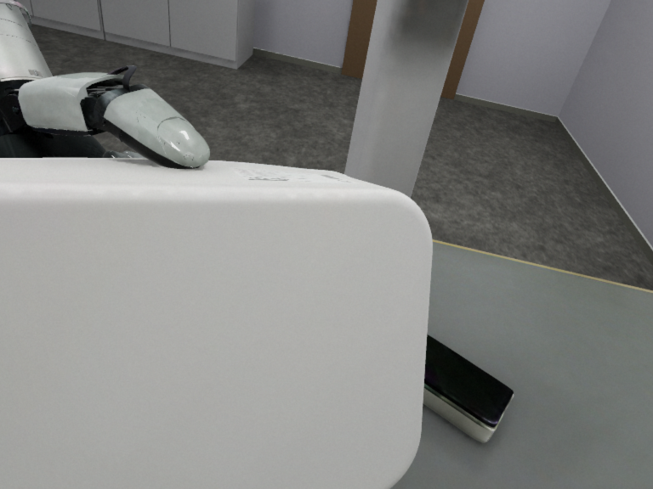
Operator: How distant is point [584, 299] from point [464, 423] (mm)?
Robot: 294mm
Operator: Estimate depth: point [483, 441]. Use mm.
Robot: 394mm
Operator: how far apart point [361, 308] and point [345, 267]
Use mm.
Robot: 26mm
